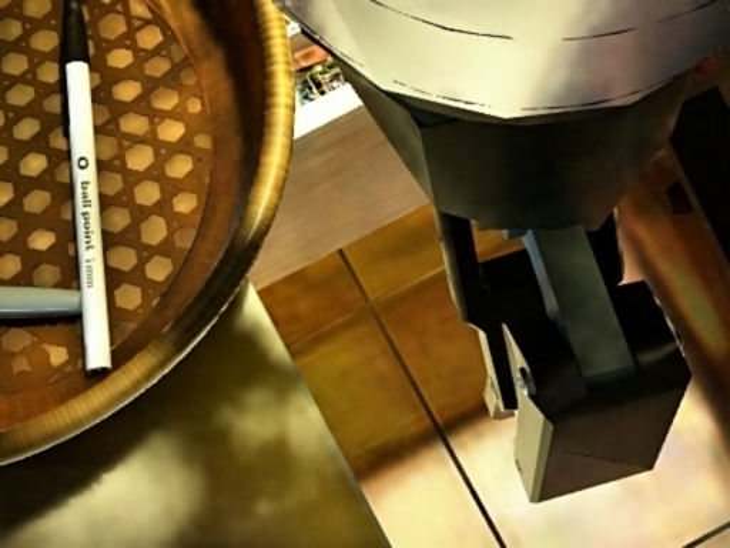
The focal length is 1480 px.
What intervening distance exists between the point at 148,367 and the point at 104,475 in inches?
2.57

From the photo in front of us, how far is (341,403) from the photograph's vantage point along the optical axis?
146.9 centimetres

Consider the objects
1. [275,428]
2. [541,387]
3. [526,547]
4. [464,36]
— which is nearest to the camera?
[464,36]

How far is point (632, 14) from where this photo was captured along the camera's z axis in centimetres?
16.9

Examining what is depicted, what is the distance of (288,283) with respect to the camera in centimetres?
151.2

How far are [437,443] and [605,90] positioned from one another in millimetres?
1277

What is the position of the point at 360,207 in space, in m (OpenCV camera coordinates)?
(-0.002, -0.033, 0.729)

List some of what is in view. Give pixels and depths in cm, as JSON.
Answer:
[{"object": "grey marker", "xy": [62, 297], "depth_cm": 50.9}, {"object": "white pen", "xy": [70, 62], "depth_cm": 54.0}]

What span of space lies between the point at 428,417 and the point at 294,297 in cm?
18.4

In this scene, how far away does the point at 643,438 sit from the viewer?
0.905 ft

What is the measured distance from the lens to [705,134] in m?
1.414

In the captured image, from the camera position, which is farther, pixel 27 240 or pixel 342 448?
pixel 342 448

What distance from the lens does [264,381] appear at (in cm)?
51.5

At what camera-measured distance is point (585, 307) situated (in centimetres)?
25.7

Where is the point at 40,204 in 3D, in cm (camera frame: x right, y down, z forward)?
(-11.7, -2.5, 53.3)

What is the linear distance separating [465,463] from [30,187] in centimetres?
95.9

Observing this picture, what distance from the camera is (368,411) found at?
4.806 ft

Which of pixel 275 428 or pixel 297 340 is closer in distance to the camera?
pixel 275 428
